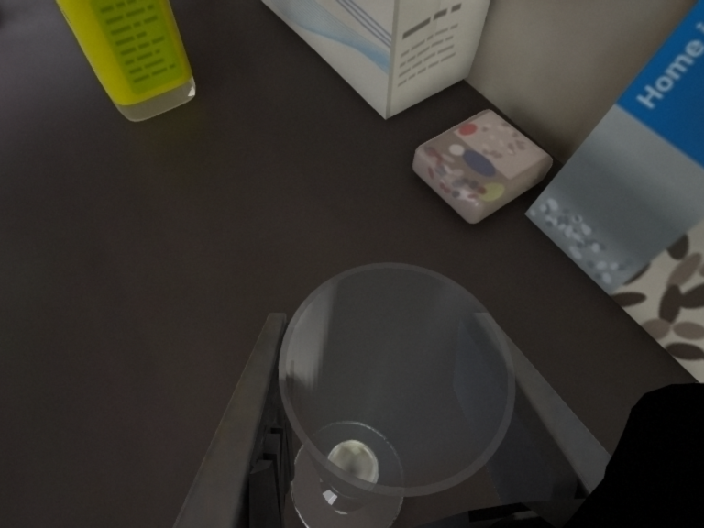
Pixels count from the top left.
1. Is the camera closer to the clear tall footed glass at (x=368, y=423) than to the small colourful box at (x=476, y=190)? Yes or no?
yes
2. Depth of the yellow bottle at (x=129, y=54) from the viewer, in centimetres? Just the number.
24.4
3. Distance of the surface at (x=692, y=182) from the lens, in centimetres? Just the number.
19.0
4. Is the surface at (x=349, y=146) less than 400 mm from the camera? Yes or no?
yes
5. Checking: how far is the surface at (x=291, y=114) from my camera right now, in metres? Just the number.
0.291
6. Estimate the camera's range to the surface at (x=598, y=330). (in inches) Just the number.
8.6
